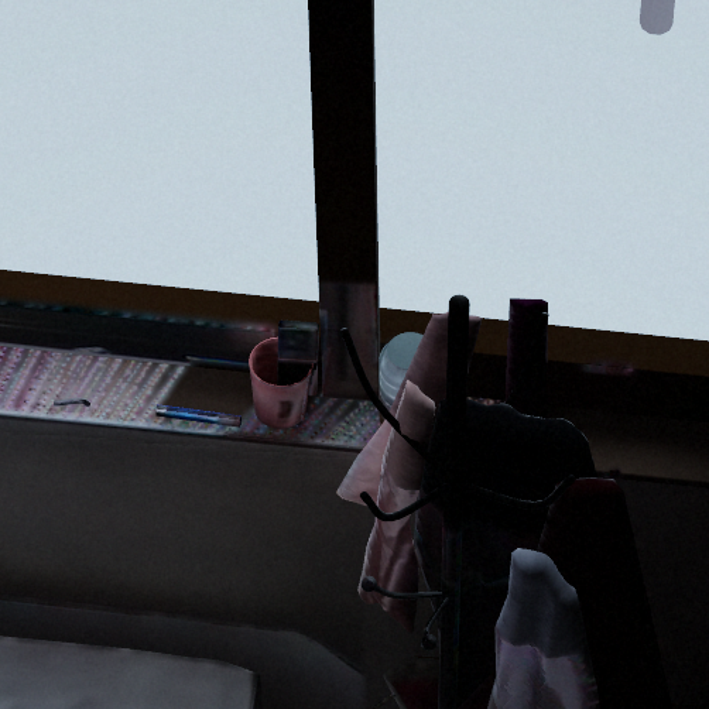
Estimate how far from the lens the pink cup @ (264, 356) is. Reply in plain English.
It's 15.7 ft away.

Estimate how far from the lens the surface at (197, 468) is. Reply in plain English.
It's 16.1 ft away.

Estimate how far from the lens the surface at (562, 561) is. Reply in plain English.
It's 14.5 ft away.

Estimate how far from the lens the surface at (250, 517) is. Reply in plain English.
It's 16.3 ft away.

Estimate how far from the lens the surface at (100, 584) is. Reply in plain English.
It's 16.9 ft away.

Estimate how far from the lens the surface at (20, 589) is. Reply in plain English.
It's 17.1 ft away.

